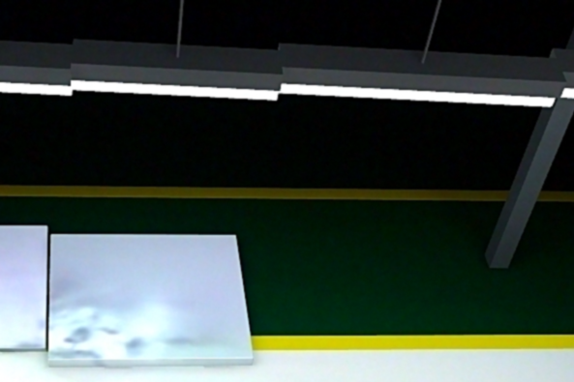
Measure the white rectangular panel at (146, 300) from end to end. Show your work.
Real size ≈ 38.0 cm
Edges: (49, 300), (245, 300)
Size in pixels = 245 − 49 = 196 px
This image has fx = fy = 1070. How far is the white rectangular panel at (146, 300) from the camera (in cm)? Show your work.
Depth = focal length × real size ÷ size in pixels = 1070 × 38.0 ÷ 196 = 207.4 cm
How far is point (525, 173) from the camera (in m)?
2.058
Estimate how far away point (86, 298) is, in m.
2.059
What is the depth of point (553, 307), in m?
2.184
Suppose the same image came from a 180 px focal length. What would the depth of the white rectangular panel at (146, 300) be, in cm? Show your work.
Depth = focal length × real size ÷ size in pixels = 180 × 38.0 ÷ 196 = 34.9 cm
